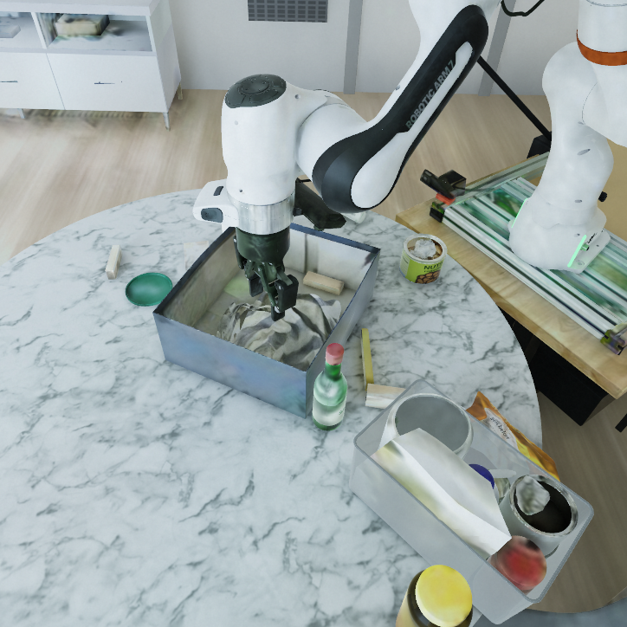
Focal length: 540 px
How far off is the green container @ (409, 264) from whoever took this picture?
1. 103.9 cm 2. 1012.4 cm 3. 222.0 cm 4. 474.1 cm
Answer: 1. 103.9 cm
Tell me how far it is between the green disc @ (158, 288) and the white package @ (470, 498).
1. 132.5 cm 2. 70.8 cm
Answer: 2. 70.8 cm
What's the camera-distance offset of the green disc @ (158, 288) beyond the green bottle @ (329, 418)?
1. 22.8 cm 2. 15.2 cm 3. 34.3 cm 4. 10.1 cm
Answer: 1. 22.8 cm
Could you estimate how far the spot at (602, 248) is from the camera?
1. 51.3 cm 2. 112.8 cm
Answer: 2. 112.8 cm
